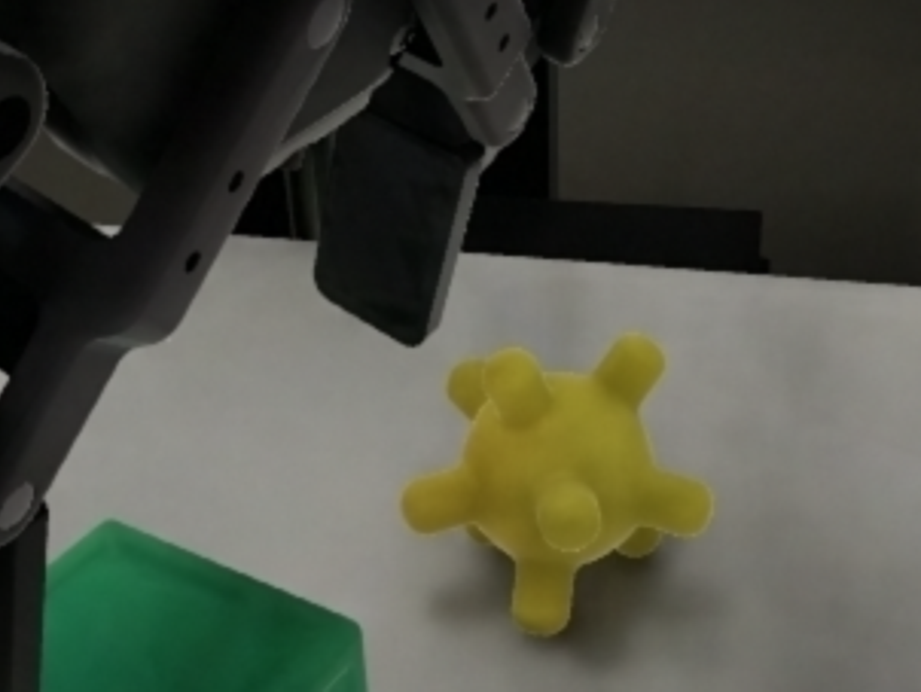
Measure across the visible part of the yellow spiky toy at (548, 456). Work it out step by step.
Physical size ≈ 6.1 cm
Edge pixels: (480, 360), (613, 548)
Apparent size = √((613 - 480)² + (548 - 360)²) = 230 px
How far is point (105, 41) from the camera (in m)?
0.144
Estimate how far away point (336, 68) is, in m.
0.186
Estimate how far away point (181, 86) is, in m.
0.159
